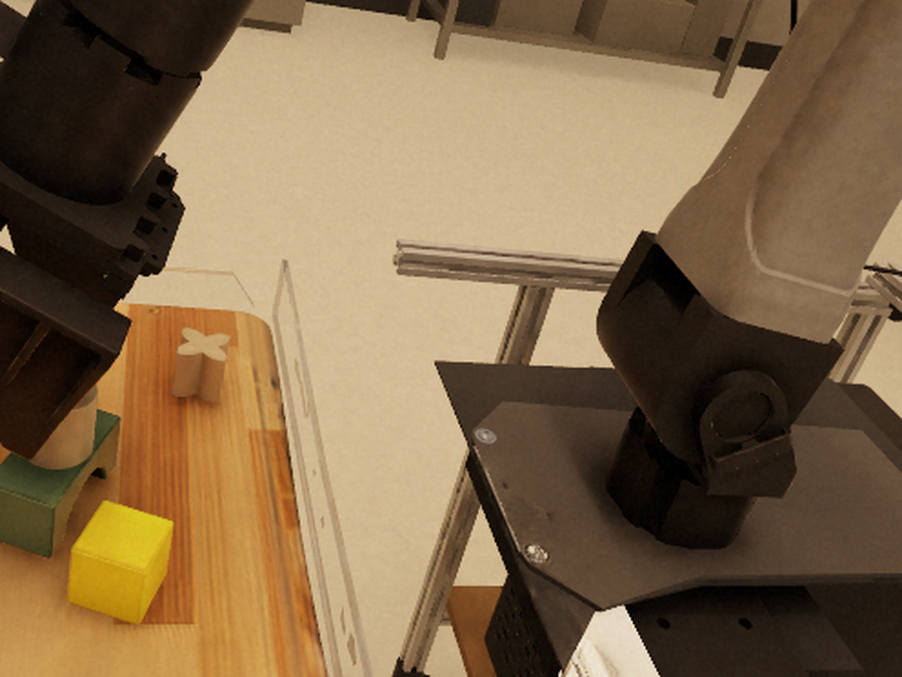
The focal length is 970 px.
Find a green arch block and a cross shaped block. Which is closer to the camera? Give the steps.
Green arch block: at (28, 495), depth: about 37.4 cm
Cross shaped block: at (202, 357), depth: about 48.3 cm
Compare the depths: 37.4 < 48.3
Closer: green arch block
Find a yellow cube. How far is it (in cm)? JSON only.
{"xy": [108, 581], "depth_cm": 36.0}
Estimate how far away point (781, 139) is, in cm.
35.2
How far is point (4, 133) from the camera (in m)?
0.304
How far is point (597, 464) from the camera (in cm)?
46.4
